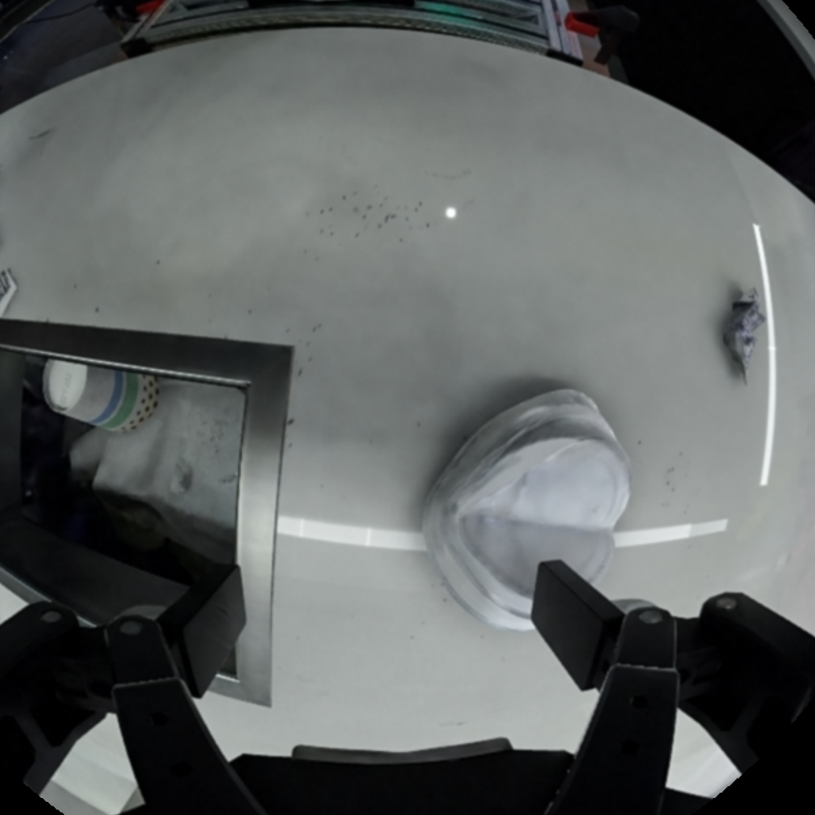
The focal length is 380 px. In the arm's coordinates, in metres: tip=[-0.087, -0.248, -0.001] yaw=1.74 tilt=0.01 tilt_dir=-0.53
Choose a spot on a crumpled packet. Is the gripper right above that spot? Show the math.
Crumpled packet: at (746, 310)
Where the gripper would land: (386, 540)
Offset right in the picture ~ 0.202 m
Offset up in the picture ~ 0.103 m
Picture right, in the arm's axes = (cos(yaw), sin(yaw)) = (cos(1.74), sin(1.74)) = (-0.168, 0.986)
Picture up, in the arm's axes = (-sin(yaw), cos(yaw)) = (-0.986, -0.168)
Move = offset right * picture right + offset up * picture up = 0.202 * (-0.168, 0.986) + 0.103 * (-0.986, -0.168) = (-0.135, 0.182) m
Goal = tip + move = (-0.087, -0.248) + (-0.135, 0.182) = (-0.222, -0.066) m
Length of the move = sqrt((-0.135)**2 + 0.182**2) = 0.227 m
Lined up (within 0.02 m)? 0.227 >= 0.02, so no
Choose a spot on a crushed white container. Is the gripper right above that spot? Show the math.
Crushed white container: at (572, 493)
Where the gripper would land: (386, 540)
Offset right in the picture ~ 0.072 m
Offset up in the picture ~ 0.021 m
Picture right, in the arm's axes = (cos(yaw), sin(yaw)) = (cos(1.74), sin(1.74)) = (-0.168, 0.986)
Picture up, in the arm's axes = (-sin(yaw), cos(yaw)) = (-0.986, -0.168)
Move = offset right * picture right + offset up * picture up = 0.072 * (-0.168, 0.986) + 0.021 * (-0.986, -0.168) = (-0.033, 0.067) m
Goal = tip + move = (-0.087, -0.248) + (-0.033, 0.067) = (-0.120, -0.181) m
Length of the move = sqrt((-0.033)**2 + 0.067**2) = 0.075 m
Lined up (within 0.02 m)? 0.075 >= 0.02, so no
